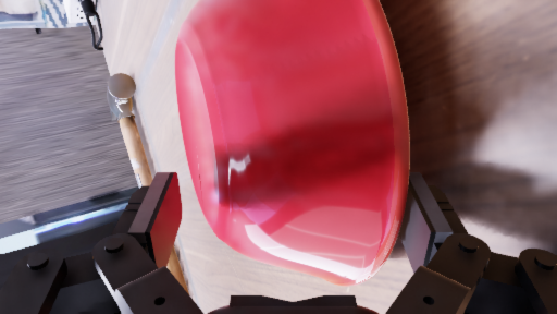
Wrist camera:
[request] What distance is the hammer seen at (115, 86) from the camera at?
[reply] About 62.1 centimeters.
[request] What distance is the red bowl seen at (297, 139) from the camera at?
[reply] About 13.9 centimeters.
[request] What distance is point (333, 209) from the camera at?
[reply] About 14.7 centimeters.
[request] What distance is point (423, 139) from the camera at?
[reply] About 16.4 centimeters.
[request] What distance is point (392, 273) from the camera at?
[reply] About 20.2 centimeters.
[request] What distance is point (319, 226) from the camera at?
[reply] About 15.2 centimeters.
